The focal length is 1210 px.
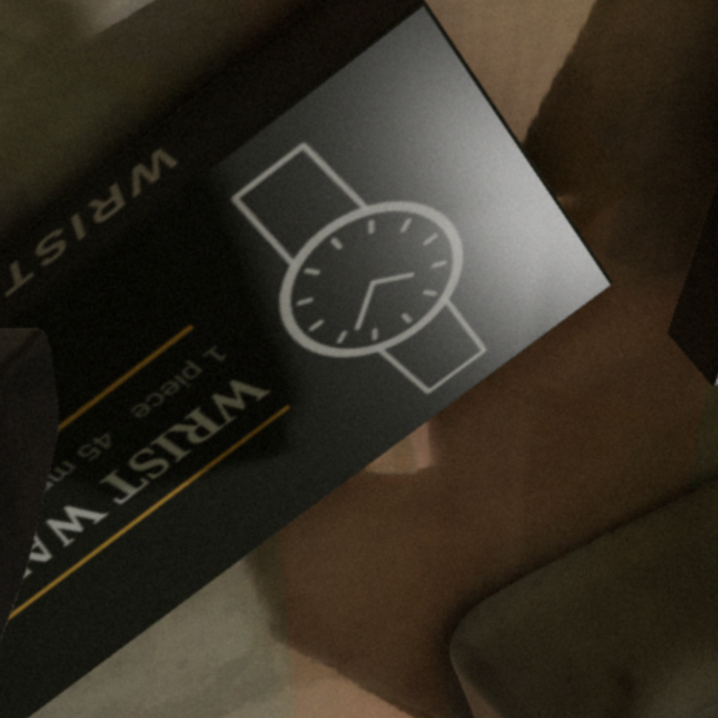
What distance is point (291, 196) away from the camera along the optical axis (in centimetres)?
22.6

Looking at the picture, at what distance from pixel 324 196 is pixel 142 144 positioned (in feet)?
0.117

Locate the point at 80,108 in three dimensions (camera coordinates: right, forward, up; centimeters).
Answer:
(-5.1, 22.4, 4.6)

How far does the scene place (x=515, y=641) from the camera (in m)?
0.361

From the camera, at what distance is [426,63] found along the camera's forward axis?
0.711 feet

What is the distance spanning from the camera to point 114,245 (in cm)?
21.9

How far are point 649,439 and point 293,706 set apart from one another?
13.4 centimetres

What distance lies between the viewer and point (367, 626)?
0.365 m

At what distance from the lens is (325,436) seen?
0.905ft

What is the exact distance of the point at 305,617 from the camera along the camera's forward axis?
13.96 inches

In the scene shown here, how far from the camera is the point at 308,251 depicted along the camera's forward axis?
0.778 ft

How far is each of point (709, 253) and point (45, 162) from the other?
14.7cm

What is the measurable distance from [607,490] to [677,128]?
0.124 metres

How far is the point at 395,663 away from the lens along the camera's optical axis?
38.1 centimetres

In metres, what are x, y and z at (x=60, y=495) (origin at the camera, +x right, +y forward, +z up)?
(-0.062, 0.257, -0.028)

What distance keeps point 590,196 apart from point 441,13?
77 millimetres

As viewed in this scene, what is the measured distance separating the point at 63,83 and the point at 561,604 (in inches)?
8.76

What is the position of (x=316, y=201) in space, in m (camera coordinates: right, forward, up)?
(-0.008, 0.229, 0.030)
